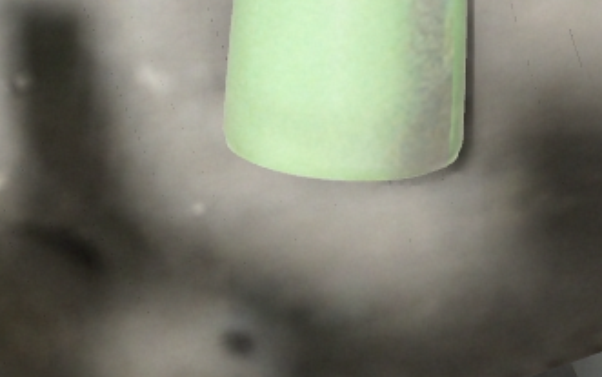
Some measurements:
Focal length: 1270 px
**Question:** how far the spot at column 248, row 321 from the spot at column 550, row 82
Measure in centimetres. Digits only.
**Answer:** 5.7

**Question:** Next, the distance between the spot at column 366, row 117 and the spot at column 211, row 206. Measure in centimetres. Digits only.
**Answer:** 4.4

**Question:** How much is the distance from the spot at column 595, row 275 to the spot at column 542, row 64 in centimetres? Digits only.
**Answer:** 3.4

**Question:** How far is the spot at column 248, row 321 from where the picture was taken in centimetres? Digits only.
**Answer:** 19.3

**Question:** depth of the spot at column 211, row 206
Measure in centimetres. Digits only.
**Answer:** 18.7

**Question:** I'd like the distance from the camera to the spot at column 550, row 82. Measure in centimetres. Digits only.
**Answer:** 18.0

**Question:** From the viewpoint of this shot, is the spot at column 575, row 283 under 40 cm away? Write 1 for yes and 0 for no.
**Answer:** 1

**Question:** Looking at this photo, what's the depth of the spot at column 542, row 64 in centimetres? Digits only.
**Answer:** 17.9

